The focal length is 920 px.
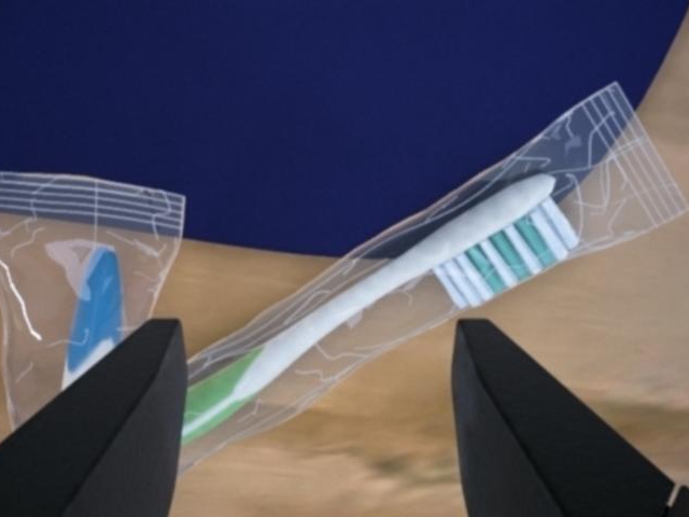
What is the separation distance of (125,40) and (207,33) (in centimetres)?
1.4

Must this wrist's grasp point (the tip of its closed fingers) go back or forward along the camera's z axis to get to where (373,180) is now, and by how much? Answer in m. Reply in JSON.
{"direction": "forward", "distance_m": 0.064}

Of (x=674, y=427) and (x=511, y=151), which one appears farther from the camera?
(x=674, y=427)

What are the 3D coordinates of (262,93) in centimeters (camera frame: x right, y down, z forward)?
(-1.4, -2.9, 15.8)

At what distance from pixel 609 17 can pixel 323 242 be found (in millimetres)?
65

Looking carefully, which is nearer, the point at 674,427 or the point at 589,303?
the point at 589,303

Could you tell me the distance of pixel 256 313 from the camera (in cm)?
19.0

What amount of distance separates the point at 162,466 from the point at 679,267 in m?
0.132

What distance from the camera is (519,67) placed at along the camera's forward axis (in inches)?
6.22

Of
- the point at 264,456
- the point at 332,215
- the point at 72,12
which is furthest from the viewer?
the point at 264,456

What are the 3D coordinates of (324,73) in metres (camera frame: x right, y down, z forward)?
(-0.003, -0.032, 0.157)

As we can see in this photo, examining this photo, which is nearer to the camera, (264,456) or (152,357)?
(152,357)

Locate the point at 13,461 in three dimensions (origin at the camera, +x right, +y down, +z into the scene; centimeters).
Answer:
(-2.7, 1.6, 7.3)

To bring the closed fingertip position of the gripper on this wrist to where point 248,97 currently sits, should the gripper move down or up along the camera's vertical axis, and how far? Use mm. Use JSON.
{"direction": "up", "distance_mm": 36}

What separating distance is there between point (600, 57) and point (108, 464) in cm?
11.6

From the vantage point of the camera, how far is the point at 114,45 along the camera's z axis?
5.98 inches

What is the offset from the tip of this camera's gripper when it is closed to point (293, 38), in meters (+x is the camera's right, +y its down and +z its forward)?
(-0.006, -0.045, 0.048)

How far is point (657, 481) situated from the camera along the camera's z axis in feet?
0.233

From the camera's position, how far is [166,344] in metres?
0.095

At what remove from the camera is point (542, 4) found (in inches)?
5.98

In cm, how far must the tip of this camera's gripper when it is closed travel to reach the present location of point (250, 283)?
8.2

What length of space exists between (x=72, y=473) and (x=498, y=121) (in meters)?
0.112

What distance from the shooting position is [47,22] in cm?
14.9

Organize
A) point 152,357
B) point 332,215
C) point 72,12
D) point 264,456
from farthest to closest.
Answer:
point 264,456, point 332,215, point 72,12, point 152,357

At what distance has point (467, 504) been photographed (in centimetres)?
9.7

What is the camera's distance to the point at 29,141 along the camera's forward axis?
161 mm
